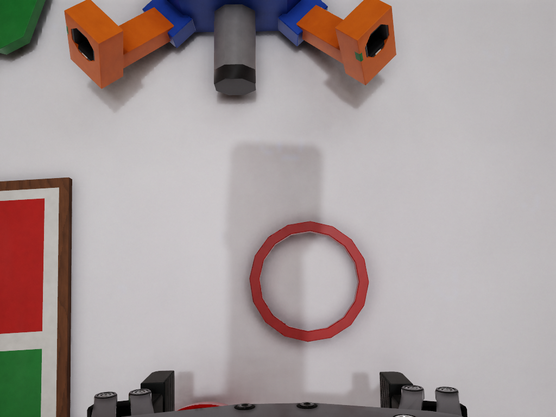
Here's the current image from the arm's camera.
the camera and the seal near <256, 280> more than 0.12 meters apart? Write 1 for yes and 0 for no.
1
How far is the seal near <256, 280> to the housing near <133, 38>?
About 0.129 meters, straight-line.
What distance separates pixel <69, 187> from the camera?
About 0.255 meters.
hey which is further back, the housing near <133, 38> or pixel <446, 406>
The housing near <133, 38> is deeper.
How far is pixel <44, 358> from pixel <346, 250>?
They're about 0.151 meters apart.
Measure the straight-line distance from pixel <446, 406> to pixel <44, 393>.
I get 0.185 meters.
How far apart are pixel <231, 408> and pixel <361, 3> in real space, point to point?
approx 0.174 meters
Is pixel <44, 358> further back in the scene than pixel <231, 408>? Write 1 for yes and 0 for no.
1
